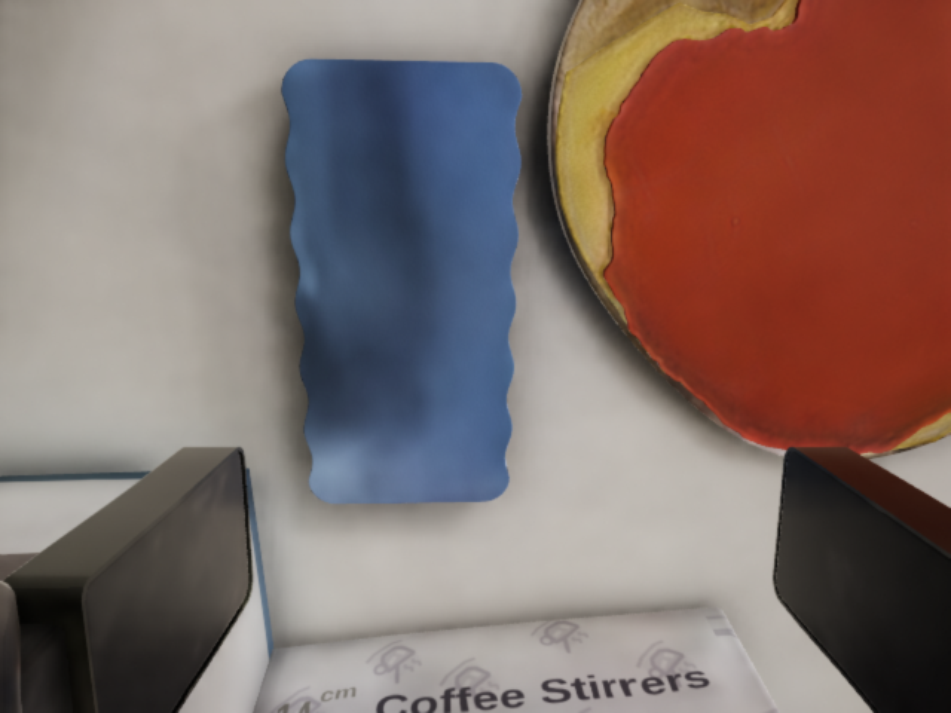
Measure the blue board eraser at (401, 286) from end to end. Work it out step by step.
Physical size ≈ 10.5 cm
Edges: (401, 61), (401, 503)
Apparent size = 503 - 61 = 442 px
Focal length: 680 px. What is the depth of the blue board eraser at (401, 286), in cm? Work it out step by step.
Distance from the camera = focal length * physical size / apparent size = 680 * 10.5 / 442 = 16.2 cm
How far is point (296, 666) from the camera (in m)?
0.203
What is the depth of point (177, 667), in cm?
7.1
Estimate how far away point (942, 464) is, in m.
0.205
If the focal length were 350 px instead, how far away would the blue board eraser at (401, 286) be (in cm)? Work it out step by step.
Distance from the camera = focal length * physical size / apparent size = 350 * 10.5 / 442 = 8.3 cm
